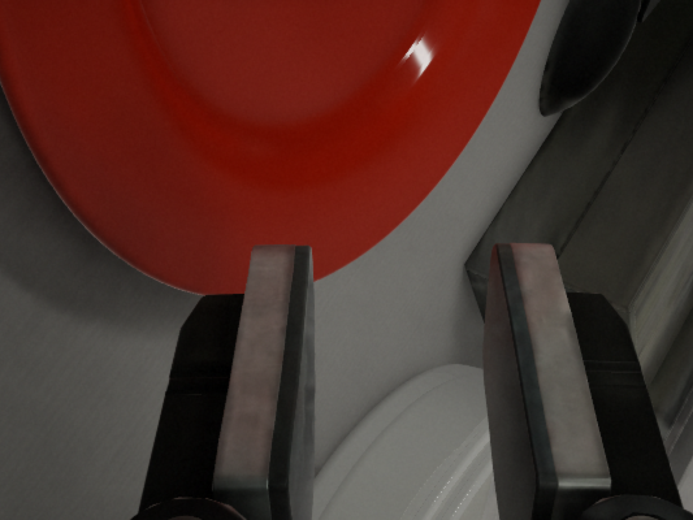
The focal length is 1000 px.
the surface at (161,306) or the red plate near (172,76) in front ... red plate near (172,76)
the surface at (178,320) camera depth (centimeters) ... 32.4
3D distance between the surface at (203,239) and the red plate near (172,76) (centimeters) ... 4.5
depth of the surface at (336,168) (centimeters) ... 32.6
